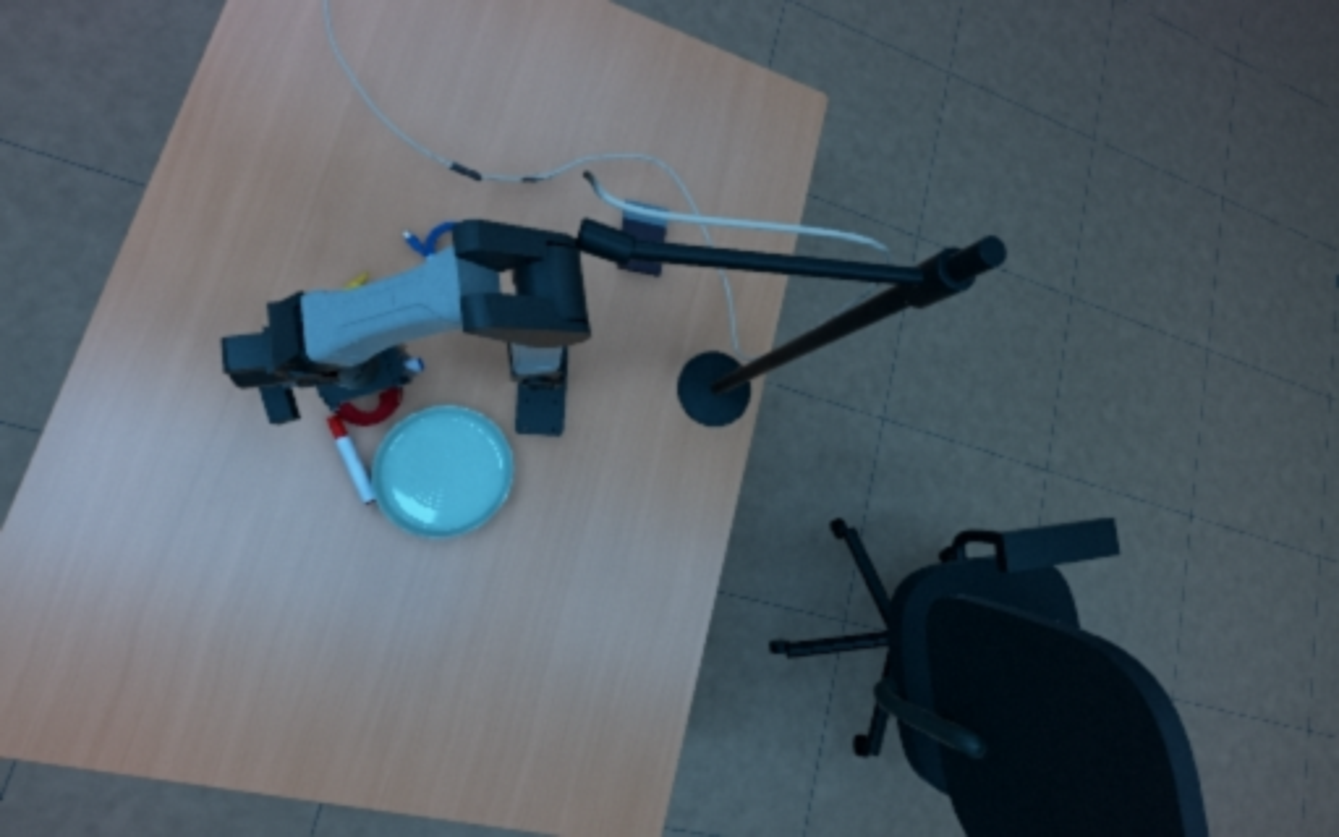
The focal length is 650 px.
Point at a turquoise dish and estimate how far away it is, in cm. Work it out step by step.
Position in the image: (422, 456)
Edge pixels: (392, 522), (491, 423)
Apparent size = sqrt((491 - 392)^2 + (522 - 423)^2) = 140 px
Real size: about 18.5 cm
Depth = focal length * real size / apparent size = 650 * 18.5 / 140 = 85.9 cm
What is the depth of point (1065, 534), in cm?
120.9
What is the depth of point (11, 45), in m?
1.476
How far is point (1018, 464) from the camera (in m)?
2.033
